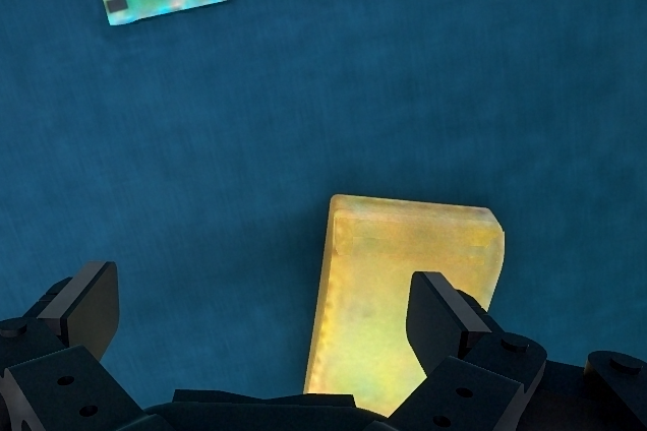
From the hand's current position, the surface at [329, 362] is to the right.
The end effector reaches the surface at [399, 397] with its fingertips after moving 6.1 centimetres right, 7.8 centimetres down and 5.3 centimetres forward.
Before approaching the surface at [374, 293], the arm must first move 4.5 centimetres right and 2.4 centimetres down.
The gripper's remaining advance to be level with the surface at [374, 293] is 4.7 centimetres.
